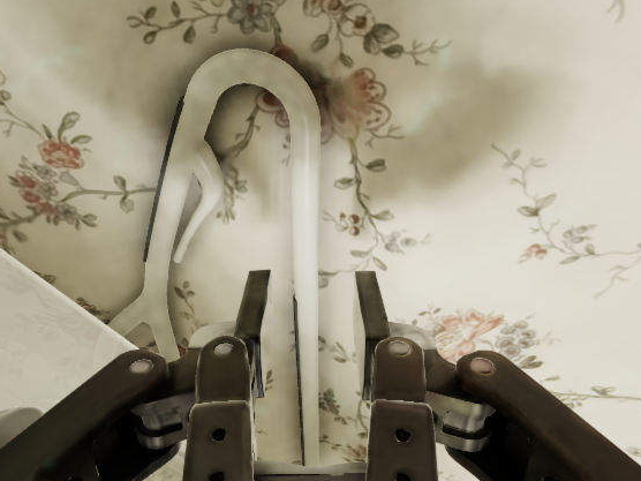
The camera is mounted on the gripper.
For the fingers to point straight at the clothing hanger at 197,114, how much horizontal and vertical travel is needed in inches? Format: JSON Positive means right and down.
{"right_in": -1.5, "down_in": -2.1}
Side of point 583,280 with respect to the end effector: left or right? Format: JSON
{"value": "right"}
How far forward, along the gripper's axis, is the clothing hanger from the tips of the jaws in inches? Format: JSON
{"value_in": 1.0}
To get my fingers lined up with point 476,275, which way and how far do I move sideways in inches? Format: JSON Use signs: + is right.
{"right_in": 2.5}
